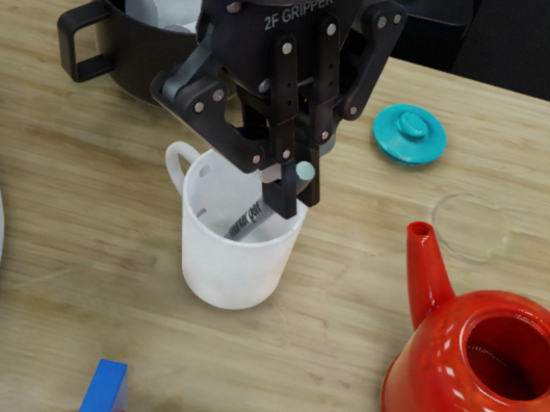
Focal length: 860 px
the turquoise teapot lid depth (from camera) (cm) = 62.4
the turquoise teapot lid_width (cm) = 5.6
